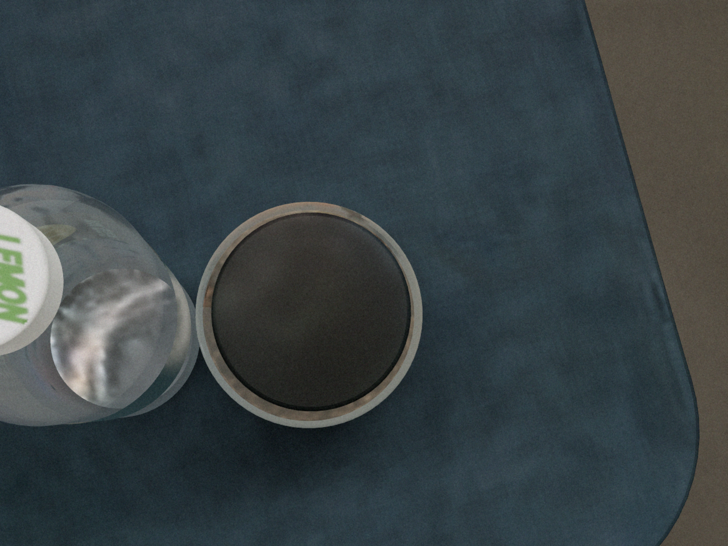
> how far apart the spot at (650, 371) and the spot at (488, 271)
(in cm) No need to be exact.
8
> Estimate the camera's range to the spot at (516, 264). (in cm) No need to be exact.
44
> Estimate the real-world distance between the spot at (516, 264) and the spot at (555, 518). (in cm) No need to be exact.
11
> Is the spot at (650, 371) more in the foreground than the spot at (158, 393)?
no
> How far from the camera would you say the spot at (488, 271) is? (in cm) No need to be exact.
44
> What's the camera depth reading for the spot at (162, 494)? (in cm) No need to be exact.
42
